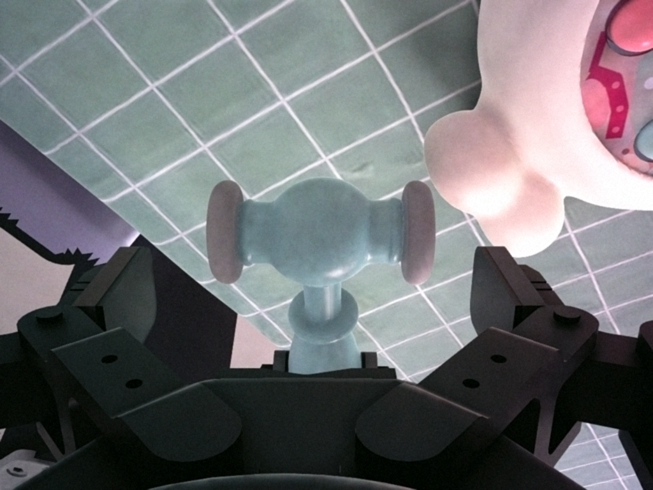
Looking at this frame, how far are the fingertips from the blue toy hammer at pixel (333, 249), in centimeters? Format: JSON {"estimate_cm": 2.0}
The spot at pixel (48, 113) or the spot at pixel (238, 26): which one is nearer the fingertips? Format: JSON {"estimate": "spot at pixel (238, 26)"}
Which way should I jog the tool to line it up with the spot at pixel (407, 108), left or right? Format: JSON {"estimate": "right"}
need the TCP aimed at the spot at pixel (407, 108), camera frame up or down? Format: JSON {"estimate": "up"}
